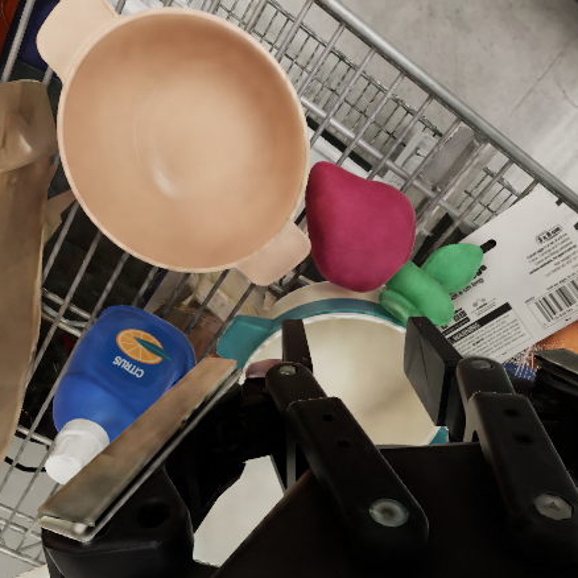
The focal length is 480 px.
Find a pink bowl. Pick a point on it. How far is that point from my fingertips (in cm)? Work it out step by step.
Where the fingertips would meet: at (352, 343), depth ~ 17.5 cm
Pink bowl: at (157, 141), depth ~ 27.5 cm
Forward = object depth - fingertip depth = 27.5 - 17.5 = 10.0 cm
Right of the fingertips ~ -9.6 cm
Down from the fingertips ~ -11.0 cm
Distance = sqrt(forward**2 + right**2 + down**2) = sqrt(10.0**2 + (-9.6)**2 + (-11.0)**2) = 17.7 cm
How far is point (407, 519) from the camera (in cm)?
7.3
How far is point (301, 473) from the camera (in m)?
0.105
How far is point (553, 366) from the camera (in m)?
0.121
